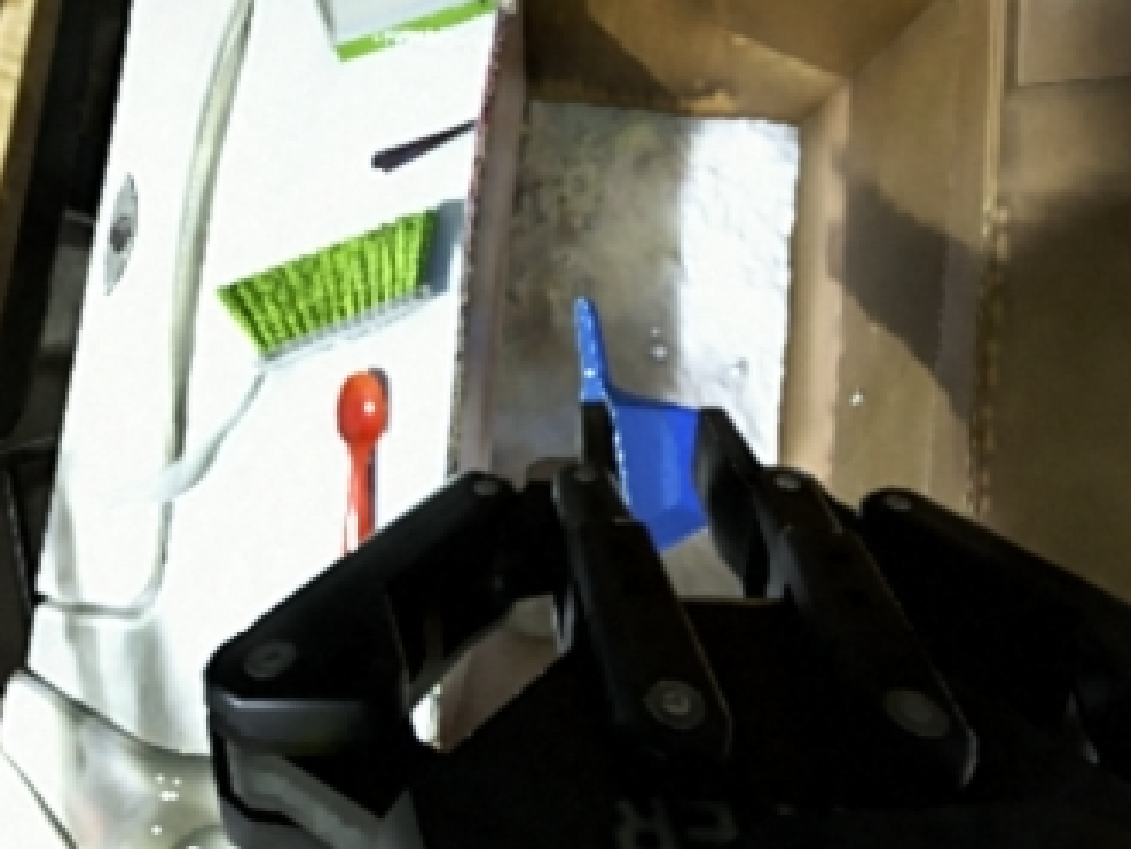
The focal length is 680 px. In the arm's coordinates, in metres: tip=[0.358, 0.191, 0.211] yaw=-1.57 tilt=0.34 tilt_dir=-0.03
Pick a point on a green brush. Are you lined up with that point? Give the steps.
Green brush: at (366, 300)
Where the gripper would land: (588, 401)
Offset right in the image: about -0.137 m
Offset up in the image: about 0.054 m
Image right, in the arm's axes = (cos(yaw), sin(yaw)) = (cos(-1.57), sin(-1.57)) = (0.001, -1.000)
Image up, in the arm's axes = (-sin(yaw), cos(yaw)) = (1.000, 0.001)
Move = offset right * image right + offset up * image up = -0.137 * (0.001, -1.000) + 0.054 * (1.000, 0.001) = (0.054, 0.137) m
Target = tip + move = (0.358, 0.191) + (0.054, 0.137) = (0.412, 0.328) m
Distance to move = sqrt(0.054^2 + 0.137^2) = 0.147 m
Lined up (within 0.02 m)? 0.147 >= 0.02, so no
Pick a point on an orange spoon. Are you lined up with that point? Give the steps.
Orange spoon: at (352, 427)
Where the gripper would land: (588, 401)
Offset right in the image: about -0.149 m
Offset up in the image: about -0.031 m
Image right, in the arm's axes = (cos(yaw), sin(yaw)) = (cos(-1.57), sin(-1.57)) = (0.001, -1.000)
Image up, in the arm's axes = (-sin(yaw), cos(yaw)) = (1.000, 0.001)
Move = offset right * image right + offset up * image up = -0.149 * (0.001, -1.000) + (-0.031) * (1.000, 0.001) = (-0.031, 0.149) m
Target = tip + move = (0.358, 0.191) + (-0.031, 0.149) = (0.327, 0.340) m
Distance to move = sqrt((-0.031)^2 + 0.149^2) = 0.152 m
Lined up (within 0.02 m)? 0.152 >= 0.02, so no
